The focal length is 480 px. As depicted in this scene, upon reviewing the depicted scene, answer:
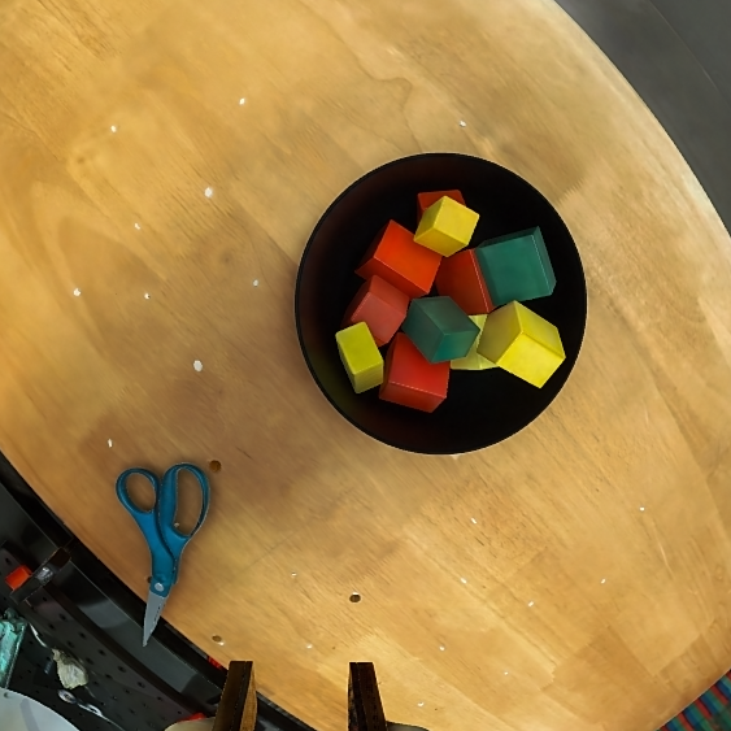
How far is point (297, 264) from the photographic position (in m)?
0.316

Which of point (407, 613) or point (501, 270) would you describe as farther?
point (407, 613)

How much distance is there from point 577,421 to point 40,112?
49.0 centimetres

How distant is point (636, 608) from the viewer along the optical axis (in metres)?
0.393

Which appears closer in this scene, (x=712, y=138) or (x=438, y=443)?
(x=438, y=443)

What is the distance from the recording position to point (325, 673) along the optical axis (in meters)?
0.381

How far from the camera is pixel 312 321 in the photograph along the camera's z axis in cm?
28.3

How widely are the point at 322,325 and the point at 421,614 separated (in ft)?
0.861

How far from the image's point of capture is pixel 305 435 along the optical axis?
338mm

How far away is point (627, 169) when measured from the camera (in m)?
0.317

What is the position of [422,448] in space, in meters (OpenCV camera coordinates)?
(0.034, 0.048, 0.276)

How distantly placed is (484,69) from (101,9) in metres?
0.307

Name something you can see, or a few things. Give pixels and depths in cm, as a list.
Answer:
- blue scissors (164, 536): 33.7 cm
- yellow block (362, 353): 26.4 cm
- green block (517, 270): 27.0 cm

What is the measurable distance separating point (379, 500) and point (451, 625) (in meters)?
0.147

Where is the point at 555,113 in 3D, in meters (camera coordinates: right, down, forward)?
(0.147, -0.185, 0.307)

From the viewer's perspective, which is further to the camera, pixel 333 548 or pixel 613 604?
pixel 613 604

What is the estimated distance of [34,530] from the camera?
0.344m

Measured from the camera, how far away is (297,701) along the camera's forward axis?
0.388m
